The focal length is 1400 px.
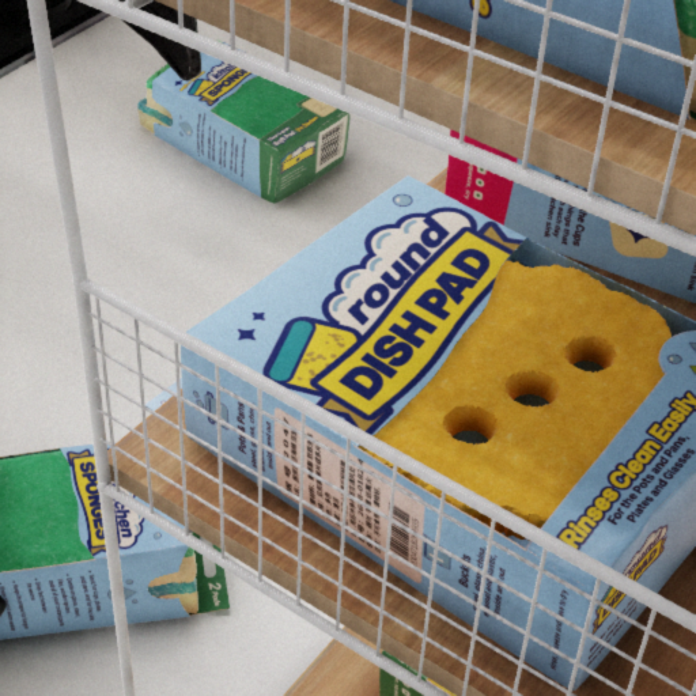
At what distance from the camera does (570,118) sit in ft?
0.806

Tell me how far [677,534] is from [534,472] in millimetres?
44

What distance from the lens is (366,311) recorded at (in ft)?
1.296

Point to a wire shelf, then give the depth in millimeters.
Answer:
[218,511], 372 millimeters

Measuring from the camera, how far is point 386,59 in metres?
0.258

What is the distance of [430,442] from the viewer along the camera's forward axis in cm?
36.0

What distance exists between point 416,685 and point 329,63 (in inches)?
6.70

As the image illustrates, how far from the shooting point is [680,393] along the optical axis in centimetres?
37.4

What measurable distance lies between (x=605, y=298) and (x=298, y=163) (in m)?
0.516

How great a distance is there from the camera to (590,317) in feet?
1.307

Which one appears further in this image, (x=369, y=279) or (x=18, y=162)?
(x=18, y=162)

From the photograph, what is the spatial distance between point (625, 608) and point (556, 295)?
9.6cm

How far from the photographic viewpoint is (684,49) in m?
0.241

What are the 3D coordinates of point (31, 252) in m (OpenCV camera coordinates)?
(-0.194, -0.059, 0.860)

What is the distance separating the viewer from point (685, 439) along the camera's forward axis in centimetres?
36.1

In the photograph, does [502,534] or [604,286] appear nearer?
[502,534]

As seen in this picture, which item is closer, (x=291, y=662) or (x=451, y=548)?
(x=451, y=548)

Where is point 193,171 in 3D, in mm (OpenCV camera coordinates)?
(-102, -117, 928)
